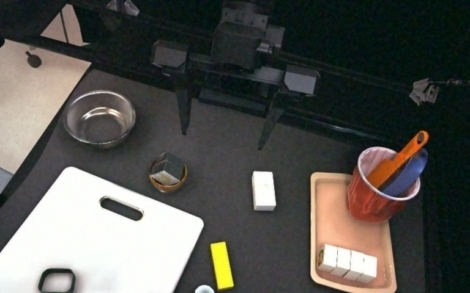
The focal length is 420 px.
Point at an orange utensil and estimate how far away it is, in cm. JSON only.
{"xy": [384, 172], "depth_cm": 71.8}
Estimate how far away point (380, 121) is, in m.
0.921
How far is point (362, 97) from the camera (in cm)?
95.8
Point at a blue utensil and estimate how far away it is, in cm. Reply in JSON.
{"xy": [410, 173], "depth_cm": 68.1}
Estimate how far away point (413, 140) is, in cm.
66.7
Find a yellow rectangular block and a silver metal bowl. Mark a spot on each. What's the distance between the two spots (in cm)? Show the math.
Yellow rectangular block: pixel (223, 273), depth ≈ 66.4 cm
Silver metal bowl: pixel (108, 100), depth ≈ 81.8 cm
Offset across the image ≈ 37.2 cm
Depth offset = 81.8 - 66.4 = 15.4 cm
Straight-line distance = √(offset across the image² + depth offset²) = √(37.2² + 15.4²) = 40.3 cm
